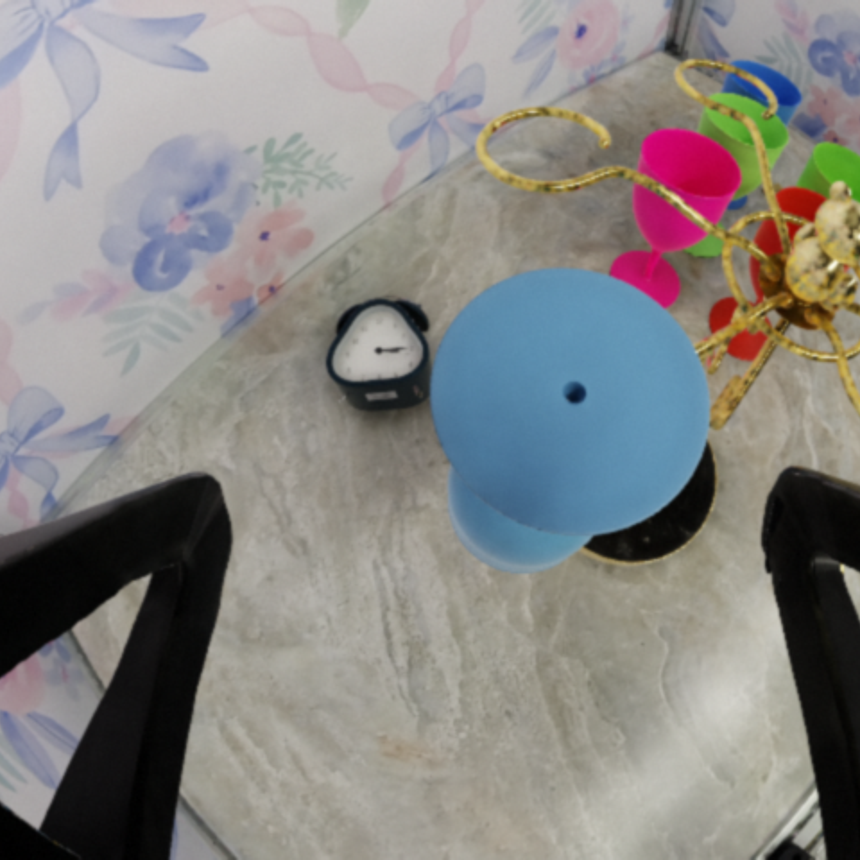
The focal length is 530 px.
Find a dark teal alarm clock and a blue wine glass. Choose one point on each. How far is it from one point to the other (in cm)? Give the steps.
Dark teal alarm clock: at (389, 343), depth: about 43.8 cm
Blue wine glass: at (524, 398), depth: about 13.6 cm
Gap across the image: about 10.7 cm
Depth gap = 43.8 - 13.6 = 30.2 cm
Total distance = sqrt(gap across the image^2 + depth gap^2) = sqrt(10.7^2 + 30.2^2) = 32.0 cm
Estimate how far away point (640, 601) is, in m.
0.406
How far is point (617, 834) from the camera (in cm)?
33.7
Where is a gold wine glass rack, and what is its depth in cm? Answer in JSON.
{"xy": [846, 230], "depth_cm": 12.7}
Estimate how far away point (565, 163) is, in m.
0.569
